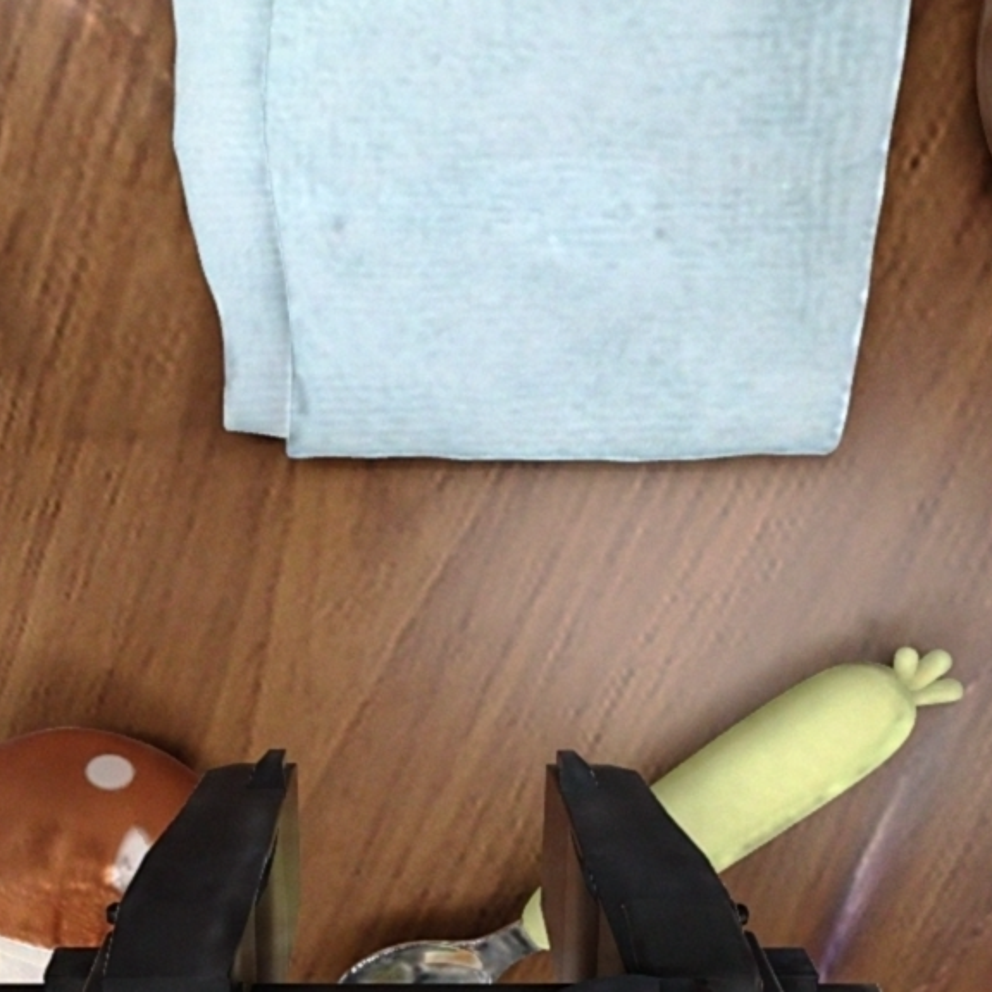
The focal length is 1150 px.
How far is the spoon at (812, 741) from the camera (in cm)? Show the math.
True size ≈ 2.1 cm
Edges: (782, 695), (845, 790)
Size in pixels = √((845 - 782)² + (790 - 695)²) = 114 px
Depth = focal length × true size / size in pixels = 1150 × 2.1 / 114 = 21.2 cm
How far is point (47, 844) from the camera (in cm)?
19.1
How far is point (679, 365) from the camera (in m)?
0.208
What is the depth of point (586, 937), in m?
0.132
